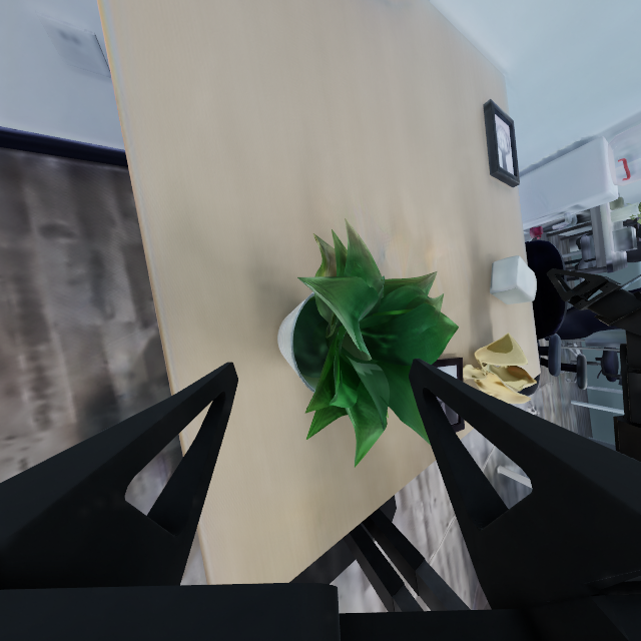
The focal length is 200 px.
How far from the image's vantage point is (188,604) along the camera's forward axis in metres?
0.026

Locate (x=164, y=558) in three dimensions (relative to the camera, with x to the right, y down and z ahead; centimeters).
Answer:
(-4.8, 7.3, 6.1)

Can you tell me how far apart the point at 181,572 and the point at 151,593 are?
0.229 feet

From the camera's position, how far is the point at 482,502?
0.072 m

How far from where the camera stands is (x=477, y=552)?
0.067 meters

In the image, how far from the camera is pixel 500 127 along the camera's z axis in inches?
23.41

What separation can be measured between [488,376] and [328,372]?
47.0 centimetres

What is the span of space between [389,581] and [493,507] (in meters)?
0.839

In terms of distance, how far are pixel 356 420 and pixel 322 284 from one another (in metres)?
0.101

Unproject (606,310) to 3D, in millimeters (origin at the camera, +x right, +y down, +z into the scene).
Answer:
(584, -19, 402)

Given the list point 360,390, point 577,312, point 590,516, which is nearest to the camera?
point 590,516

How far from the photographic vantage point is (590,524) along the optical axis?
0.039 m

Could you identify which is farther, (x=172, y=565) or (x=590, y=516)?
(x=172, y=565)

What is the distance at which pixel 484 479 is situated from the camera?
7.6 centimetres

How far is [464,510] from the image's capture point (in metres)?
0.072

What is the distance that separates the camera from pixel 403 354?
0.557ft

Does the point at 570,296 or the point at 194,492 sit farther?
the point at 570,296
